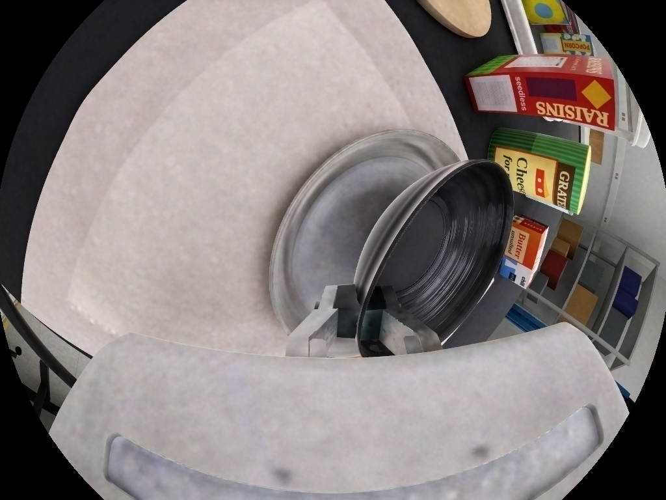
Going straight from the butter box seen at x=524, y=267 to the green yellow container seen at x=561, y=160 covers 0.194 m.
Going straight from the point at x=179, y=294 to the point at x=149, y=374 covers 0.071 m.
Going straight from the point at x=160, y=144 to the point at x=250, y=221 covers 0.060 m.
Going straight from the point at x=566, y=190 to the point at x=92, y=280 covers 0.334 m.
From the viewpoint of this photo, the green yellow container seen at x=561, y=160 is 0.113 m away.
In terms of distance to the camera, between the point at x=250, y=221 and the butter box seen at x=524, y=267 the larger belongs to the butter box seen at x=524, y=267.
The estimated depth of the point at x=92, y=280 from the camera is 0.080 m.
